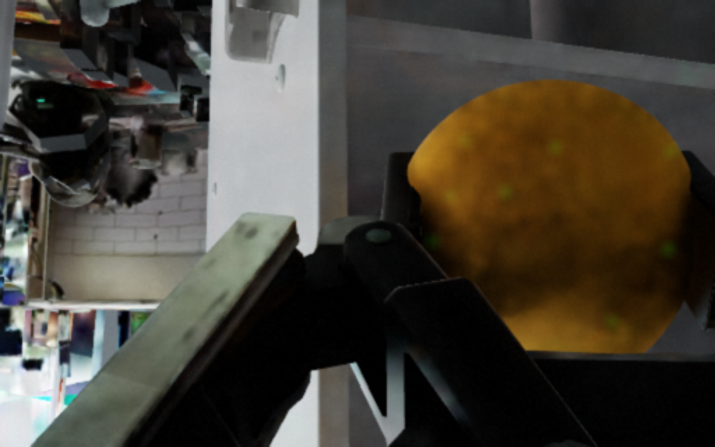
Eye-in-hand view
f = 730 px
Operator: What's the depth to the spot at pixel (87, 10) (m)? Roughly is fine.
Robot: 0.41 metres
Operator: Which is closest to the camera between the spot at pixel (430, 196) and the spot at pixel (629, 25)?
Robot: the spot at pixel (430, 196)
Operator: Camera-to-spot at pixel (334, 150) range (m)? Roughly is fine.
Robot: 0.21 metres
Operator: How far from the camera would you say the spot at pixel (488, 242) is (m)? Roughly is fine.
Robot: 0.13 metres
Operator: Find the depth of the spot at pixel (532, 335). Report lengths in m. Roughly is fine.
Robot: 0.13 metres
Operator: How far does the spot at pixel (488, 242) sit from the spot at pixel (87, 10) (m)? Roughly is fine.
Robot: 0.35 metres
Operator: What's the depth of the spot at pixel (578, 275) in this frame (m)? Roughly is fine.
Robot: 0.13 metres
